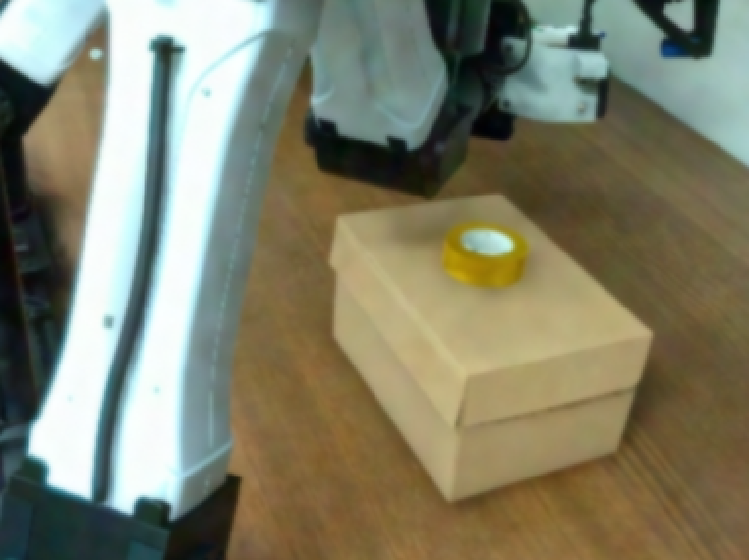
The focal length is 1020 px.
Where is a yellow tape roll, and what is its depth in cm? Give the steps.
Position in the image: (490, 252)
Edges: (444, 249), (526, 261)
Span in pixels = sqrt((526 - 444)^2 + (261 - 249)^2) = 83 px
Actual span ≈ 5.5 cm
Distance from the camera = focal length * actual span / span in pixels = 1020 * 5.5 / 83 = 67.6 cm
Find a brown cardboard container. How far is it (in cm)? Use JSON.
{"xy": [405, 323], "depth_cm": 64.4}
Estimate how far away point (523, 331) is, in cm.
63.0
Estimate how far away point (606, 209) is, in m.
1.01
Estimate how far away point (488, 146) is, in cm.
110.3
